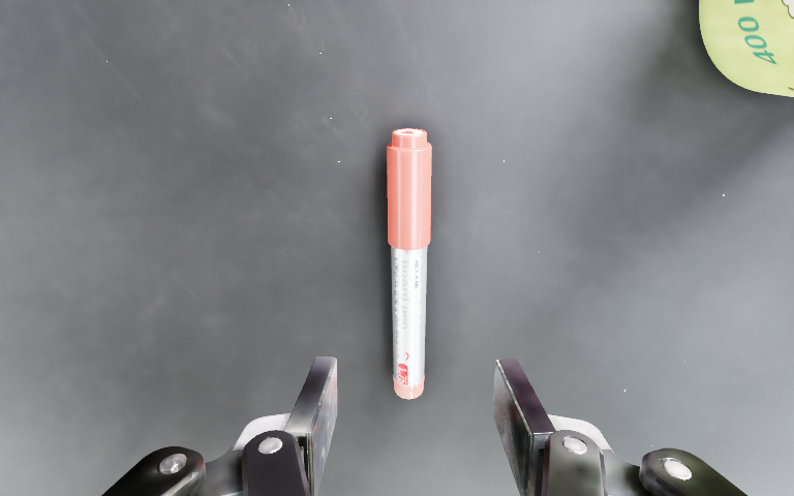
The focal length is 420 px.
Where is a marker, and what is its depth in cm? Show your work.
Pixel: (408, 365)
Endpoints: (392, 322), (424, 322)
Size in pixels = 424 - 392 = 32 px
Physical size ≈ 1.6 cm
Distance from the camera = focal length * physical size / size in pixels = 420 * 1.6 / 32 = 21.0 cm
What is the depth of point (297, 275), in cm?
21.1
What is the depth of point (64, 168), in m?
0.185
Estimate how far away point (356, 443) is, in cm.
26.6
